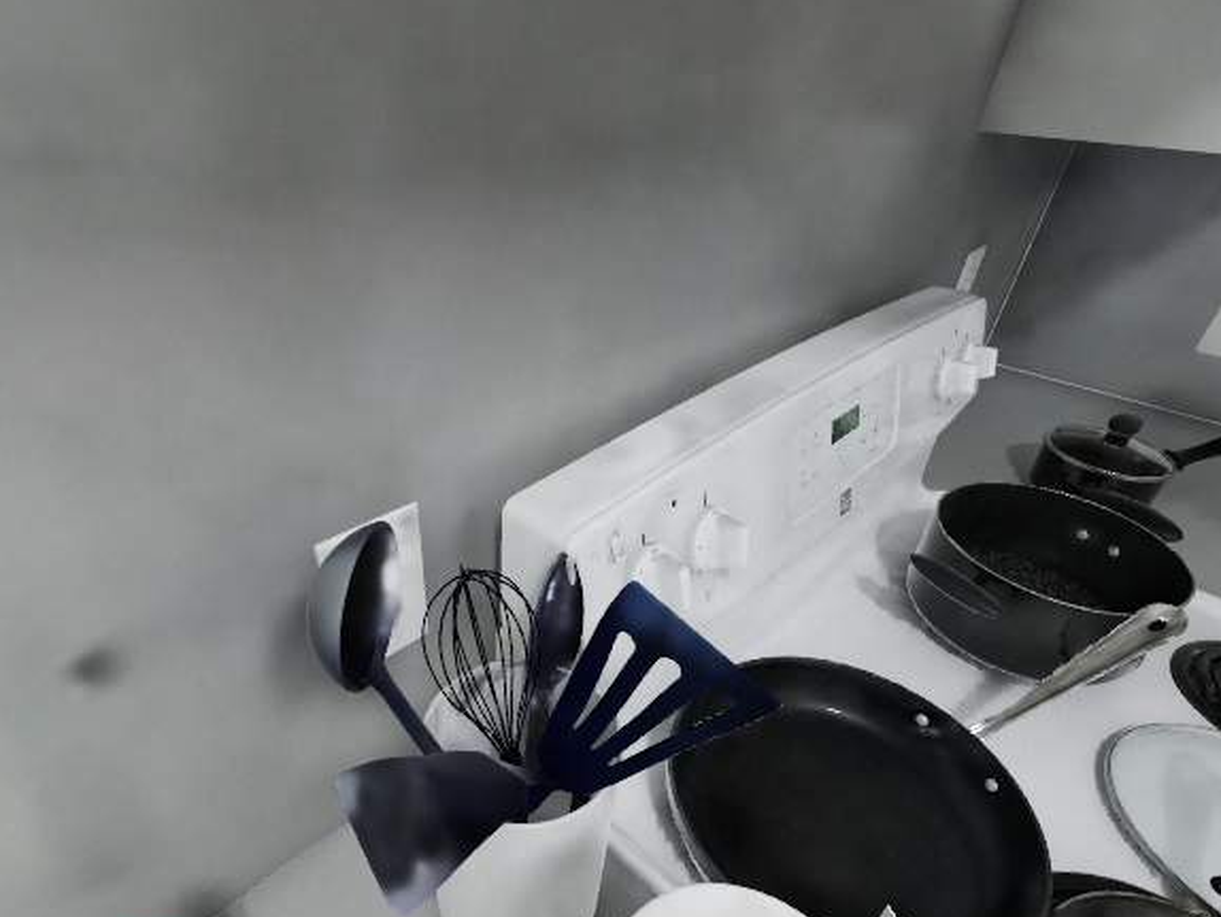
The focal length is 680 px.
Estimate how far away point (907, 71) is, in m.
0.613
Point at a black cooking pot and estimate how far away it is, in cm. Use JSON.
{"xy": [1122, 558], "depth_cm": 73.9}
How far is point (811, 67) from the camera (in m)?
0.509
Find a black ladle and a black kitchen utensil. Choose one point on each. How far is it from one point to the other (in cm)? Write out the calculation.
Black ladle: pixel (366, 571), depth: about 36.4 cm
Black kitchen utensil: pixel (445, 809), depth: about 27.6 cm
Difference across the image: about 10.5 cm
Depth difference = 36.4 - 27.6 = 8.8 cm
Total distance = sqrt(difference across the image^2 + depth difference^2) = sqrt(10.5^2 + 8.8^2) = 13.7 cm
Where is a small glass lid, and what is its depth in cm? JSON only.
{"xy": [1139, 458], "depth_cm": 89.8}
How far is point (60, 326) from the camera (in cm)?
26.3
